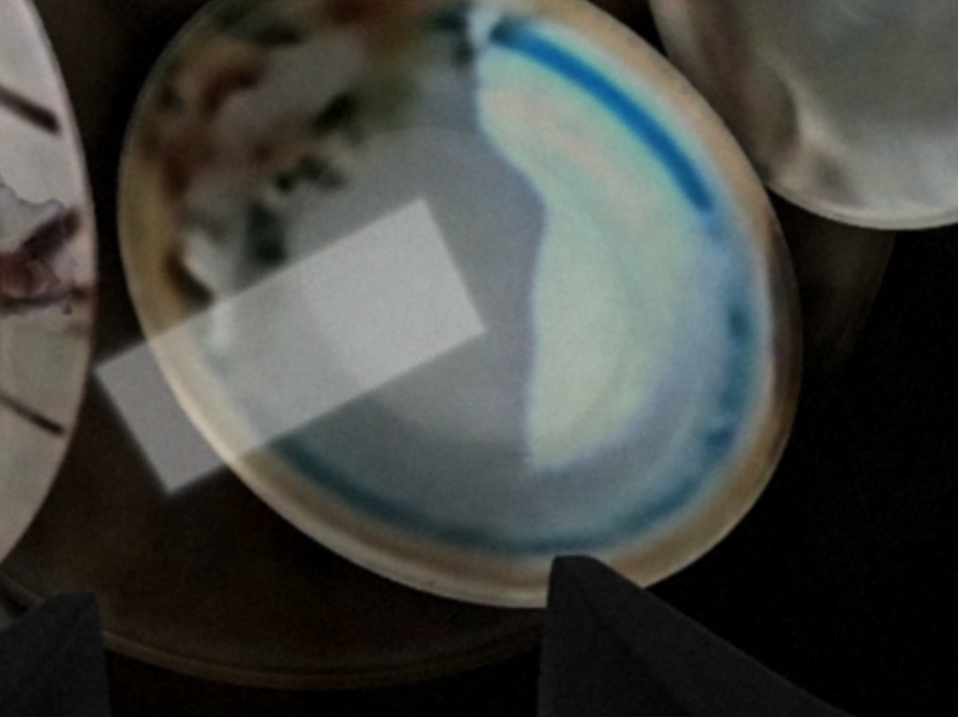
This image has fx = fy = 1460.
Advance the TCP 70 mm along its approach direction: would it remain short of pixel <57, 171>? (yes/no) Yes
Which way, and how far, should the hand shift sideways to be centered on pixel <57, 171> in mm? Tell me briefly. Estimate: 44 mm left.
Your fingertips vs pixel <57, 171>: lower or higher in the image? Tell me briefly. The fingertips are lower in the image.
